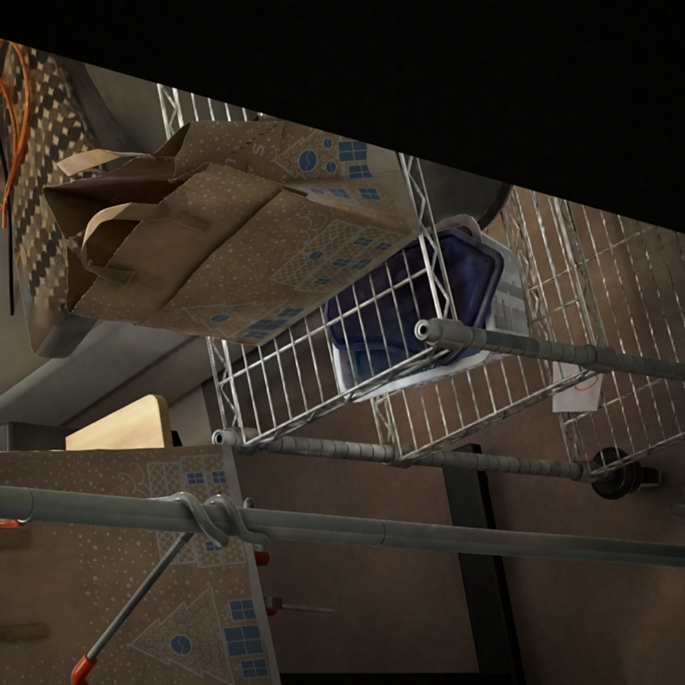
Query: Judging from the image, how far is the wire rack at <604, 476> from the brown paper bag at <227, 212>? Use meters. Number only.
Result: 1.10
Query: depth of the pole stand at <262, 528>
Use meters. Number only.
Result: 1.77
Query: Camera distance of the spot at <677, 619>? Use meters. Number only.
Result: 3.02
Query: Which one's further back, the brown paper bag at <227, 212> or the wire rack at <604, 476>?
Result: wire rack
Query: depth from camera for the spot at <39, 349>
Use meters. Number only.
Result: 3.48
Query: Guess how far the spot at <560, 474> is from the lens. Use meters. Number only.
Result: 2.86
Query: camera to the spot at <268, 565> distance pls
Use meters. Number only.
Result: 3.73
